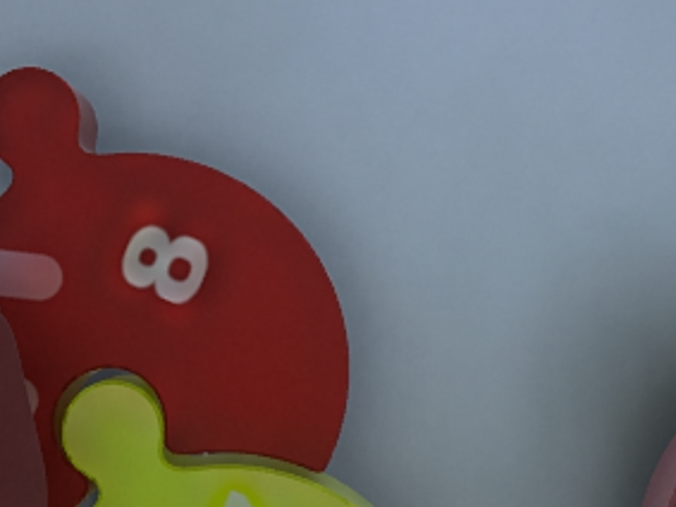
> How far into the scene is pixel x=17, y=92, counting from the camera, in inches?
6.3 inches.
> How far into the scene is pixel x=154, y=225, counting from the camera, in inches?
6.2 inches.
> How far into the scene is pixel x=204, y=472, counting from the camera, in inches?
6.2 inches.
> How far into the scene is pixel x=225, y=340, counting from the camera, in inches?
6.2 inches.
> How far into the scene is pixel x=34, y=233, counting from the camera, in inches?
6.2 inches.
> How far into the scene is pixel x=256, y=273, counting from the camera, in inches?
6.2 inches.
